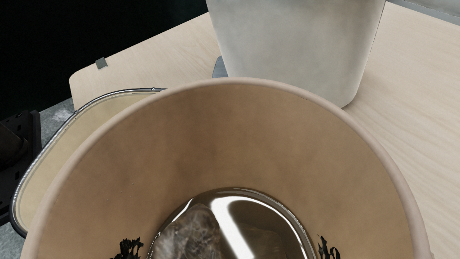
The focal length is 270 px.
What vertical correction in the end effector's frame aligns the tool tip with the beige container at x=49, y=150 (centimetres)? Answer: Down by 2.0 centimetres.
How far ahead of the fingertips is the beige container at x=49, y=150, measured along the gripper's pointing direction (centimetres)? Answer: ~12.6 centimetres.
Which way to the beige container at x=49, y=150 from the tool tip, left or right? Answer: Left.
